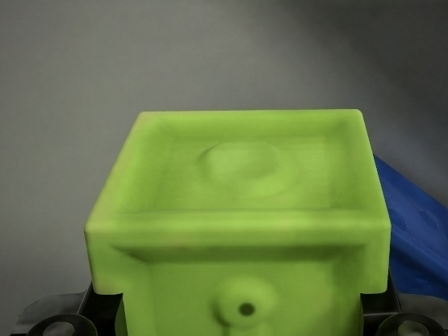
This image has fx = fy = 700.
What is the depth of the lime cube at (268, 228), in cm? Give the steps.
Physical size ≈ 5.3 cm
Edges: (84, 228), (390, 228)
Apparent size = 390 - 84 = 306 px
Distance = focal length * physical size / apparent size = 700 * 5.3 / 306 = 12.1 cm
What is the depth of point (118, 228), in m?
0.121
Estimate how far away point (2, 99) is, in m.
0.258
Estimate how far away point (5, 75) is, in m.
0.254
